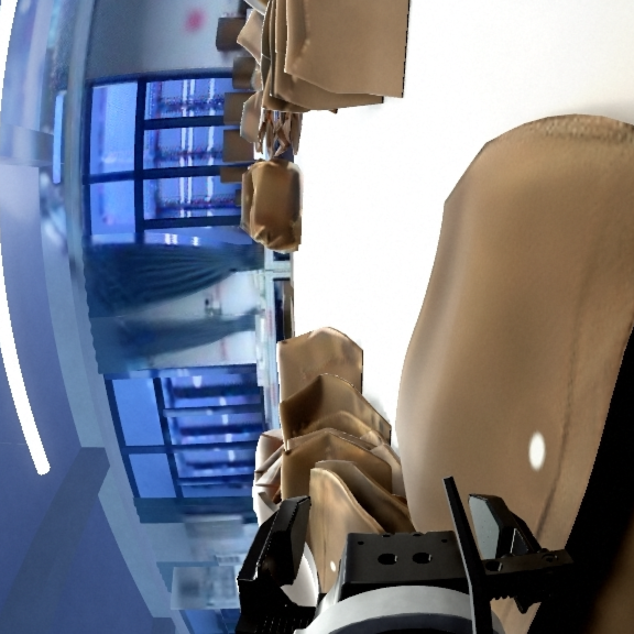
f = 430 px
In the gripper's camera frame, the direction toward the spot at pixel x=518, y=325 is up.
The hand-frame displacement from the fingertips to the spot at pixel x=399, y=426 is 23 millimeters right, 55 millimeters down and 278 millimeters forward.
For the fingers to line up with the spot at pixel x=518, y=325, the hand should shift 90 millimeters right.
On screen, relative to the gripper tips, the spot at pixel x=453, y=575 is lower.
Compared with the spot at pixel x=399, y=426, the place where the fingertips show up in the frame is lower.
